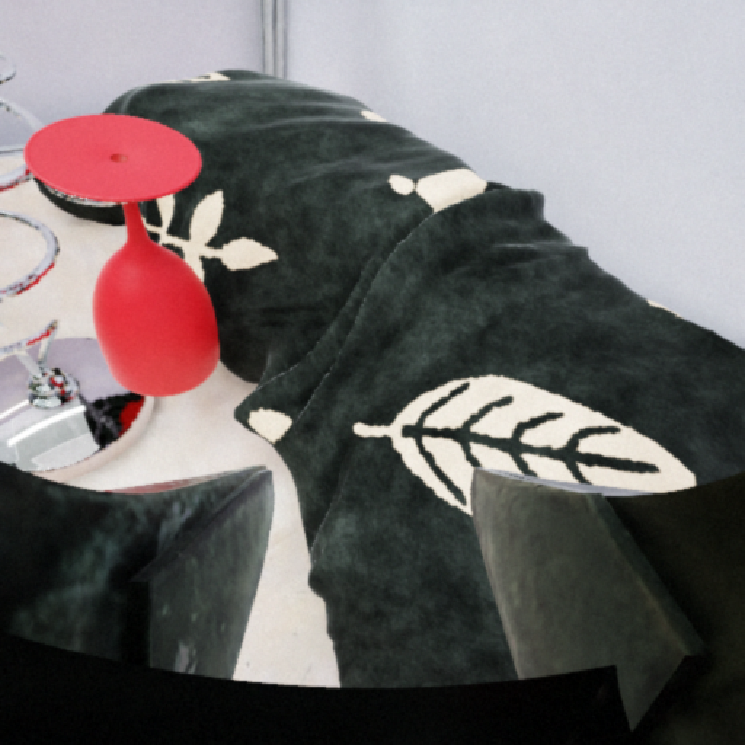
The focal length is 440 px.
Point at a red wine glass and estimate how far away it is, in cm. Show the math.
Position in the image: (166, 317)
Edges: (95, 115), (202, 382)
Size in pixels = sqrt((202 - 95)^2 + (382 - 115)^2) = 288 px
True size: about 17.7 cm
Depth = focal length * true size / size in pixels = 440 * 17.7 / 288 = 27.0 cm
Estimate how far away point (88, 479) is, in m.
0.359
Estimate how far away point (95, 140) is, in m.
0.227
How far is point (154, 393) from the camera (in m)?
0.323
